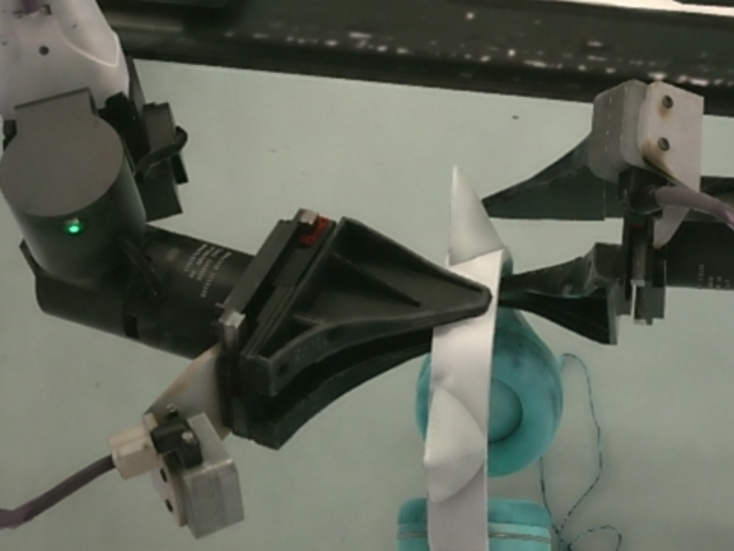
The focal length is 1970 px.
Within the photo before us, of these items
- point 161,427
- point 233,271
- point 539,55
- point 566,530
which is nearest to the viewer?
point 161,427

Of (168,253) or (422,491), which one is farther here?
(422,491)

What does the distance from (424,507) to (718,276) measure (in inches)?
7.36

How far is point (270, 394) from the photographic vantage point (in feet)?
2.928

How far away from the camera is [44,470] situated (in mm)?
1178

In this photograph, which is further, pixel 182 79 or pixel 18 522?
pixel 182 79

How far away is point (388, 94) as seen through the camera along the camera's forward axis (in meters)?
1.255

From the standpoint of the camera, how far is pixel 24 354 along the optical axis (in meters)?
1.209

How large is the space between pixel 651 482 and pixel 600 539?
0.046 m

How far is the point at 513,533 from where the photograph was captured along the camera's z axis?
3.217 ft

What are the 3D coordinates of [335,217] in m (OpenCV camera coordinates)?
(-0.020, -0.036, 1.225)

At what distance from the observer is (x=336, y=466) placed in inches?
45.67

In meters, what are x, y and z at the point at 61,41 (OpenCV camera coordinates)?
(-0.146, -0.112, 0.945)

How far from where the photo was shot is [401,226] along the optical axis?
1.218 metres

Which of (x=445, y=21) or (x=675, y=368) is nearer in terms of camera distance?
(x=675, y=368)

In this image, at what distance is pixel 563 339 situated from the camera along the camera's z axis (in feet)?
3.862

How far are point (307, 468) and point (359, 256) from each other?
246 millimetres

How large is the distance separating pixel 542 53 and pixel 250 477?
0.331 meters

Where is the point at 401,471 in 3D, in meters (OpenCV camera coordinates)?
(0.020, 0.115, 1.155)

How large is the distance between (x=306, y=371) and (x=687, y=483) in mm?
304

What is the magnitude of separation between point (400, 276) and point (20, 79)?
8.10 inches

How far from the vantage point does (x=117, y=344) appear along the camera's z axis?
1206 mm

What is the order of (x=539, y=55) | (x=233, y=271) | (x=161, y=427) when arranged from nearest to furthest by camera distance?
(x=161, y=427) → (x=233, y=271) → (x=539, y=55)
